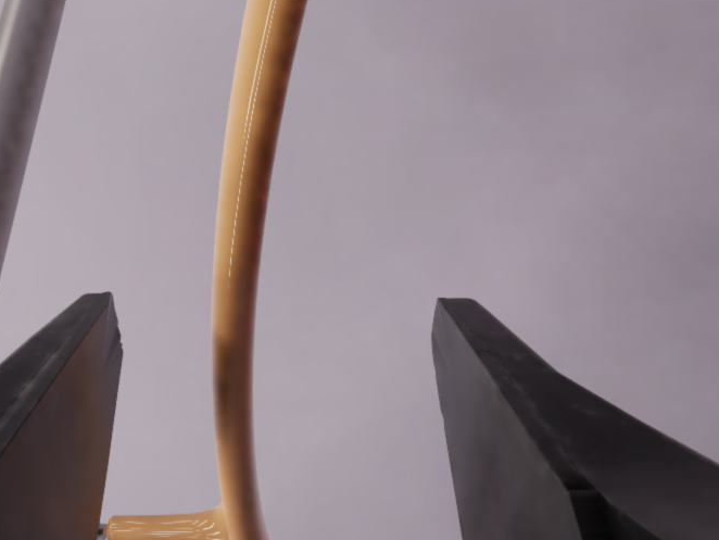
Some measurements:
What's the horizontal offset of the point at (x=33, y=233) from the tool tip in this view? Use inches.

left 5.5

From the tips of the fingers, how far forward along the approach axis is the point at (x=33, y=233)? Use inches. Digits only.

10.1

How far is the point at (x=312, y=87) from the end effector fingertips? Use inches. Digits only.

15.7

Q: lateral offset of the point at (x=106, y=178) from the end effector's fingertips. Use inches.

left 3.9

